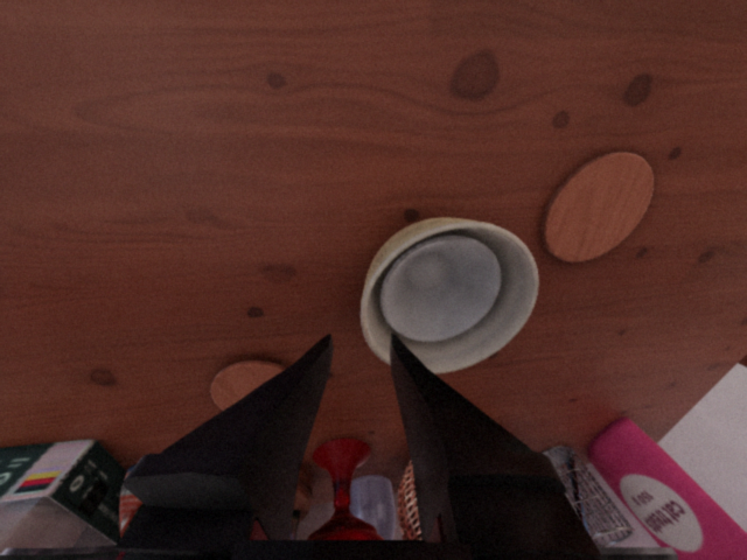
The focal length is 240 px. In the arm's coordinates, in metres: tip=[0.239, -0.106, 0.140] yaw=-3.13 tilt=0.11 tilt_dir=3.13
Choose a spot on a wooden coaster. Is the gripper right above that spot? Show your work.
Wooden coaster: pixel (583, 202)
Spot straight below the gripper: (354, 271)
Offset right in the picture ≈ 0.182 m
Offset up in the picture ≈ 0.053 m
Picture right, in the arm's axes = (cos(yaw), sin(yaw)) = (cos(-3.13), sin(-3.13)) = (-1.000, -0.012)
Picture up, in the arm's axes = (-sin(yaw), cos(yaw)) = (0.012, -1.000)
Move = offset right * picture right + offset up * picture up = 0.182 * (-1.000, -0.012) + 0.053 * (0.012, -1.000) = (-0.181, -0.055) m
Goal = tip + move = (0.239, -0.106) + (-0.181, -0.055) = (0.058, -0.161) m
Distance to move = sqrt((-0.181)^2 + (-0.055)^2) = 0.189 m
Lined up (within 0.02 m)? 0.189 >= 0.02, so no
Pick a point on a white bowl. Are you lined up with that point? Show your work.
White bowl: pixel (460, 285)
Spot straight below the gripper: (354, 271)
Offset right in the picture ≈ 0.087 m
Offset up in the picture ≈ -0.009 m
Picture right, in the arm's axes = (cos(yaw), sin(yaw)) = (cos(-3.13), sin(-3.13)) = (-1.000, -0.012)
Picture up, in the arm's axes = (-sin(yaw), cos(yaw)) = (0.012, -1.000)
Move = offset right * picture right + offset up * picture up = 0.087 * (-1.000, -0.012) + (-0.009) * (0.012, -1.000) = (-0.087, 0.008) m
Goal = tip + move = (0.239, -0.106) + (-0.087, 0.008) = (0.152, -0.098) m
Distance to move = sqrt((-0.087)^2 + 0.008^2) = 0.087 m
Lined up (within 0.02 m)? 0.087 >= 0.02, so no
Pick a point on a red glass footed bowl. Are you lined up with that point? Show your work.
Red glass footed bowl: pixel (335, 461)
Spot straight below the gripper: (354, 271)
Offset right in the picture ≈ -0.036 m
Offset up in the picture ≈ -0.264 m
Picture right, in the arm's axes = (cos(yaw), sin(yaw)) = (cos(-3.13), sin(-3.13)) = (-1.000, -0.012)
Picture up, in the arm's axes = (-sin(yaw), cos(yaw)) = (0.012, -1.000)
Move = offset right * picture right + offset up * picture up = -0.036 * (-1.000, -0.012) + (-0.264) * (0.012, -1.000) = (0.033, 0.264) m
Goal = tip + move = (0.239, -0.106) + (0.033, 0.264) = (0.272, 0.158) m
Distance to move = sqrt(0.033^2 + 0.264^2) = 0.266 m
Lined up (within 0.02 m)? 0.266 >= 0.02, so no
